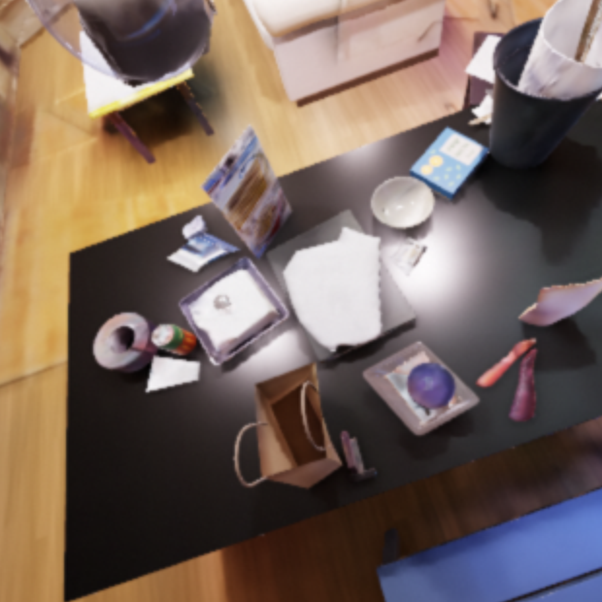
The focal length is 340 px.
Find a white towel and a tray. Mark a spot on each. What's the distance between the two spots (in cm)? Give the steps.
White towel: pixel (346, 265), depth ≈ 91.0 cm
Tray: pixel (280, 307), depth ≈ 92.7 cm
Gap in the image plane ≈ 21.1 cm
Depth gap = 92.7 - 91.0 = 1.7 cm
Total distance = √(gap in the image plane² + depth gap²) = √(21.1² + 1.7²) = 21.2 cm
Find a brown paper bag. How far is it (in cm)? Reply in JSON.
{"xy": [286, 418], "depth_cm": 83.3}
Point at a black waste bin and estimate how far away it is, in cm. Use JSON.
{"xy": [527, 123], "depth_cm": 83.1}
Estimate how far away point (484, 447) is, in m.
0.750
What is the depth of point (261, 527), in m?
0.755
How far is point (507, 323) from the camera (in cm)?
84.2
